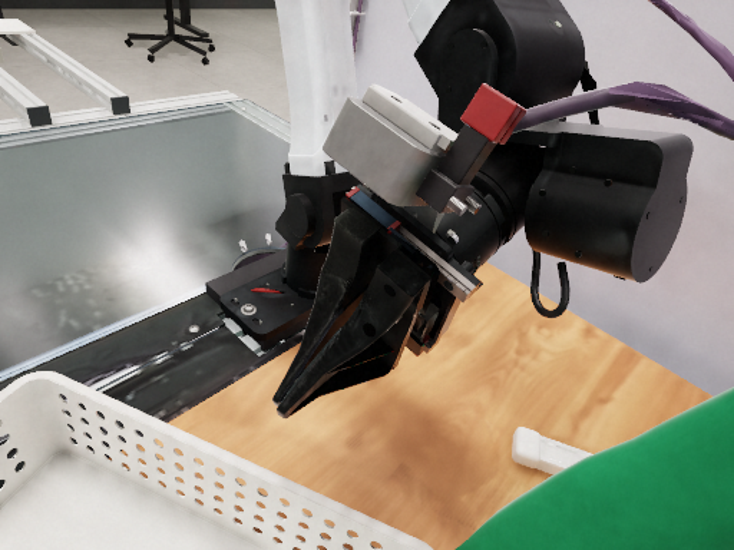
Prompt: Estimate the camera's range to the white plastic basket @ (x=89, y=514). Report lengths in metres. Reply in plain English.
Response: I'd say 0.324m.

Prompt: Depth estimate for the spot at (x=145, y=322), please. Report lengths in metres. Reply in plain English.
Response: It's about 0.465m away.

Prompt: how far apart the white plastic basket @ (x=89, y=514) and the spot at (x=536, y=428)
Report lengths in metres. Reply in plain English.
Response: Straight line: 0.372m.

